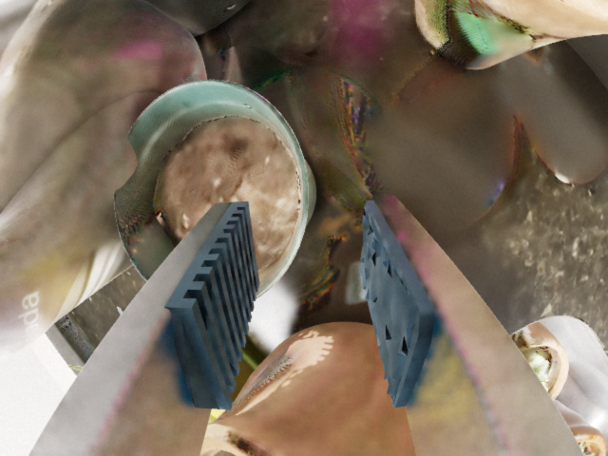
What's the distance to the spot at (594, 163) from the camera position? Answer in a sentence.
I'd say 0.147 m.
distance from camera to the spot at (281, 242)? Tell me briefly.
Looks like 0.134 m.
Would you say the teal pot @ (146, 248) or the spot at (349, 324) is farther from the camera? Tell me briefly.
The spot at (349, 324), I'd say.
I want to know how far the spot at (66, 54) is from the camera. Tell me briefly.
Around 0.086 m.
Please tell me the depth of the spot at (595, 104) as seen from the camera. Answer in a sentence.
That's 0.140 m.
